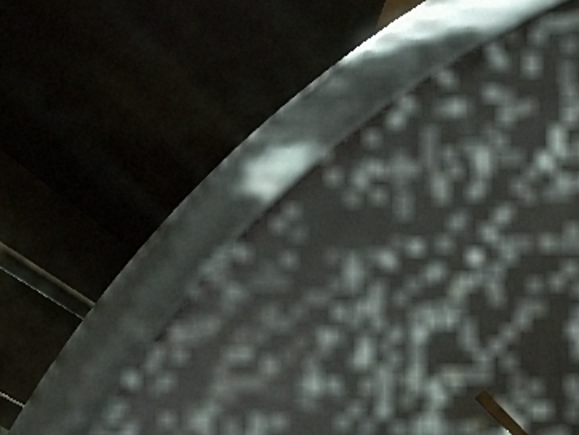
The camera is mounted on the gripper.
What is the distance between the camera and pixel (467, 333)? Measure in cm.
18.7 centimeters
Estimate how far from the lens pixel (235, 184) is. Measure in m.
0.164 meters
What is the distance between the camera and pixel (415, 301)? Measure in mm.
177 millimeters
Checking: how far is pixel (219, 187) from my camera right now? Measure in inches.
6.6 inches
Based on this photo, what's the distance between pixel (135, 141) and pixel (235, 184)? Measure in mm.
877 millimeters
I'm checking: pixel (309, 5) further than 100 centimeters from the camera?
No
